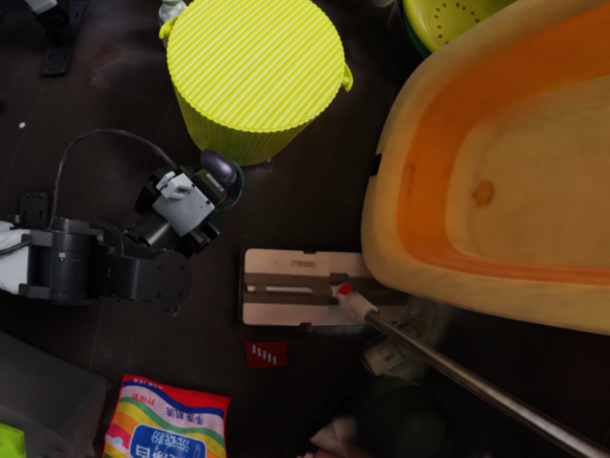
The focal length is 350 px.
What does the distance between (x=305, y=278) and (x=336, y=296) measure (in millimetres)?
75

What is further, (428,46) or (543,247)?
(428,46)

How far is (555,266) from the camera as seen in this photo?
41.6 centimetres

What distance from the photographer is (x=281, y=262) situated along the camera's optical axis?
666 mm

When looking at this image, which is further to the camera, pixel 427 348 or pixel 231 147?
pixel 231 147

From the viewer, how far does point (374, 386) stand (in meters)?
0.628

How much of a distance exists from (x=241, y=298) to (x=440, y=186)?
0.467 meters

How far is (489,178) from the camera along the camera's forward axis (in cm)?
67.8

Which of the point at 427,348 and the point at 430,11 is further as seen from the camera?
the point at 430,11

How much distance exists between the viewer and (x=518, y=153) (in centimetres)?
60.9

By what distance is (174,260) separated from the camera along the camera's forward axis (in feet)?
1.048

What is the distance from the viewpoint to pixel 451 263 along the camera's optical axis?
539 millimetres

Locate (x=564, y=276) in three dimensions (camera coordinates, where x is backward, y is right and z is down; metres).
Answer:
(-0.349, 0.317, 0.059)

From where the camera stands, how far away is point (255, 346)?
688mm

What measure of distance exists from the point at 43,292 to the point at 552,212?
720mm

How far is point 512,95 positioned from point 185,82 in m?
0.572

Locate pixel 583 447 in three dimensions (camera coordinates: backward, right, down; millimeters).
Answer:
(-206, 253, 198)
